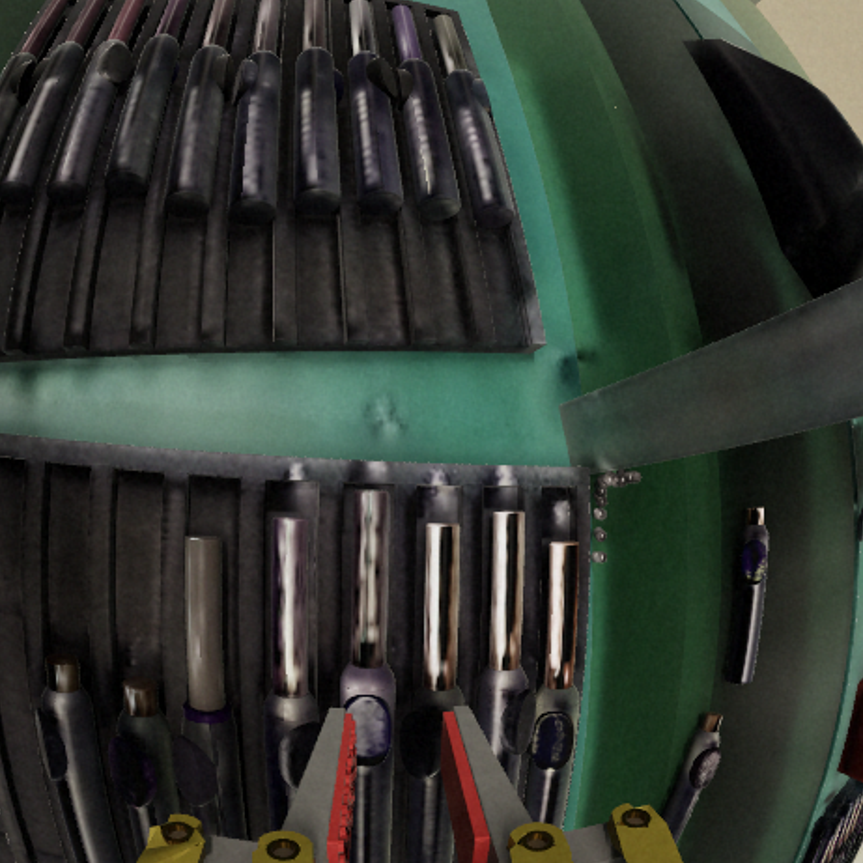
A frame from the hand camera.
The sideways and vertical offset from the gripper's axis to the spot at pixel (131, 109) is 15 cm to the left and 28 cm up.
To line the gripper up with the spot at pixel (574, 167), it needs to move 16 cm to the right.
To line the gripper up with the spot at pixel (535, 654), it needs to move 8 cm to the right.
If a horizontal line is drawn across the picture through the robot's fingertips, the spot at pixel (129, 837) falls below it.
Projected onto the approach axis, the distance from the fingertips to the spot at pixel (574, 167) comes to 20 cm.
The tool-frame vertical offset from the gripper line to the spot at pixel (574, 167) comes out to 32 cm up.
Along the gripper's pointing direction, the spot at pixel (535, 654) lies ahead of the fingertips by 12 cm.
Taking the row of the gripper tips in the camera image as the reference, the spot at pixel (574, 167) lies above it.
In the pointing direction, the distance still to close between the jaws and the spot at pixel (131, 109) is 7 cm.
